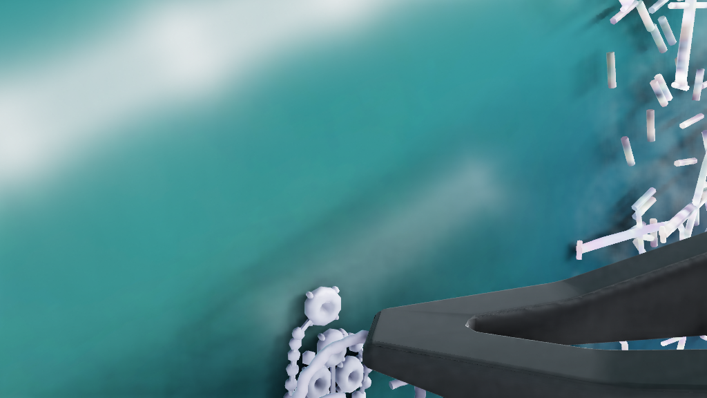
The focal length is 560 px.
Question: What distance separates the point at (260, 322) from the camera?
Answer: 4.5 inches.

Question: What's the camera depth reading for the point at (17, 193)?
Answer: 3.4 inches.

Question: Does the point at (301, 367) appear deeper in the image than the point at (121, 240)? Return a boolean.
Answer: True

Question: Work out how much farther the point at (449, 170) lies from the camera than the point at (240, 176) does.
Answer: 1.0 inches.

Question: Report the depth value at the point at (302, 345).
Answer: 4.7 inches.

